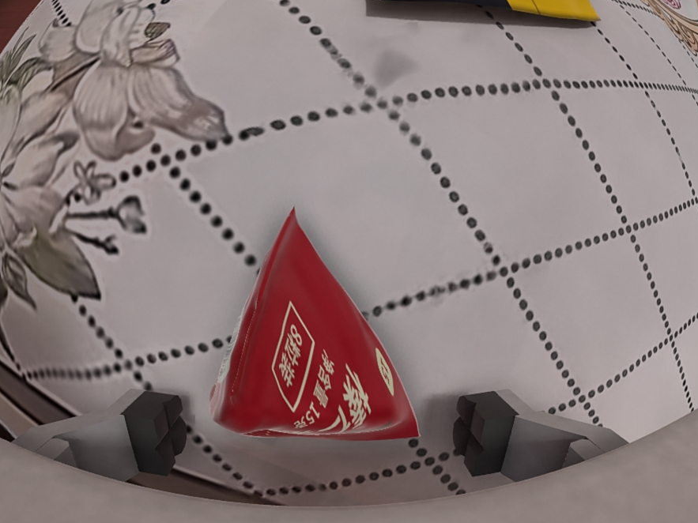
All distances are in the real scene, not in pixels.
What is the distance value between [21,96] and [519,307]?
0.639 feet

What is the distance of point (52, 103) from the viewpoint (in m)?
0.08

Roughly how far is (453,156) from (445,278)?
3.7 cm

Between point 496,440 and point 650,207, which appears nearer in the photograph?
point 496,440

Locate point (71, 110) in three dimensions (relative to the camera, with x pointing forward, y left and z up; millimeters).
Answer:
(78, 88, 49)

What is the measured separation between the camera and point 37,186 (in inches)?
3.19

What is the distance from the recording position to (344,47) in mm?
87

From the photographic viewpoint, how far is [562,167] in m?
0.10

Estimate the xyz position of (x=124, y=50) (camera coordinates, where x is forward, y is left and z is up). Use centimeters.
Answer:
(7.8, 6.9, 6.7)

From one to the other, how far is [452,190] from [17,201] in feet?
0.49

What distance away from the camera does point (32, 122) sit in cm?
7.7

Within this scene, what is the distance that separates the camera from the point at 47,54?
0.246 ft

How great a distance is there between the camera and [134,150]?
0.276ft

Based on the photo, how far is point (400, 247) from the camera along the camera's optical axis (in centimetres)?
10.0

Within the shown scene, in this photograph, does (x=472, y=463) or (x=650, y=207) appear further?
(x=650, y=207)

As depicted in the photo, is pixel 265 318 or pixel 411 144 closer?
pixel 265 318

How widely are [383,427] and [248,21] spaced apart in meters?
0.12
